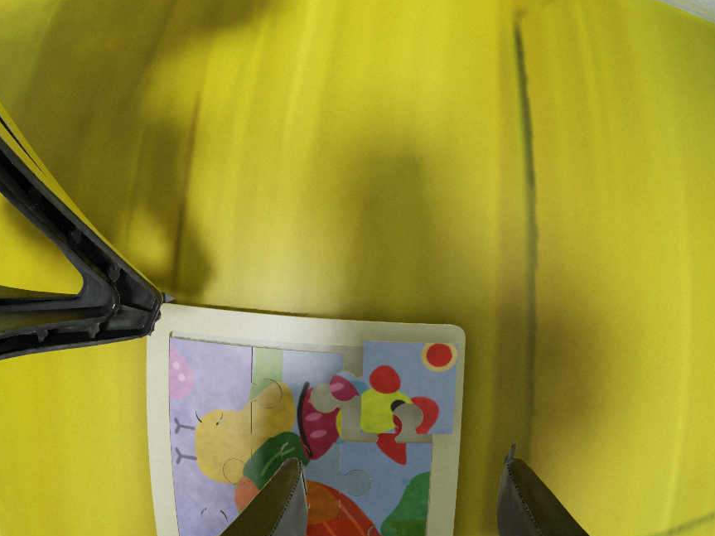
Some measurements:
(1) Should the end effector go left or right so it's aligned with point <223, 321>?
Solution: Left
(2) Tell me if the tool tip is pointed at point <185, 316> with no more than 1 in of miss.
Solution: No
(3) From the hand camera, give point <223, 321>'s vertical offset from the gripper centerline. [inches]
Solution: 0.4 in up
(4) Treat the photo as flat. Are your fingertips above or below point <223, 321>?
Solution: Below
